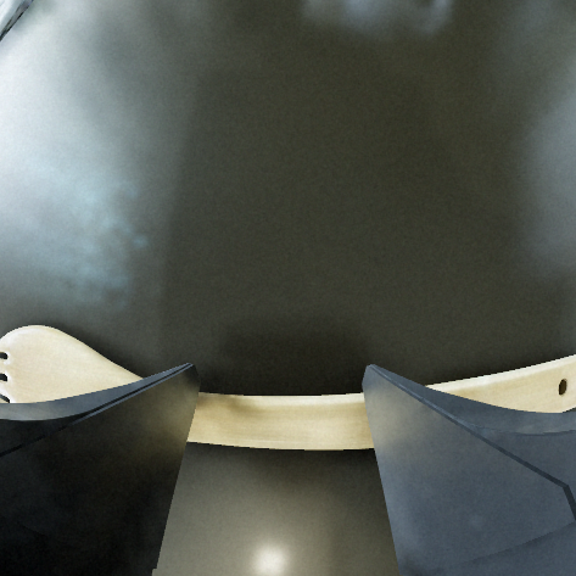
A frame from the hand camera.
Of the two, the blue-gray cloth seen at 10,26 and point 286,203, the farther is the blue-gray cloth seen at 10,26.
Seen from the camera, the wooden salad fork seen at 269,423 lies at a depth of eleven centimetres.
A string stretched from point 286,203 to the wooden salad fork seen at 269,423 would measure nine centimetres.
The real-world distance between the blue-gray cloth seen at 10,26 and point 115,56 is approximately twenty centimetres.
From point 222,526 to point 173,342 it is nine centimetres.
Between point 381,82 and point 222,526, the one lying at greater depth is point 381,82.
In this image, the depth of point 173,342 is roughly thirteen centimetres.
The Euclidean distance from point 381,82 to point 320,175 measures seven centimetres.
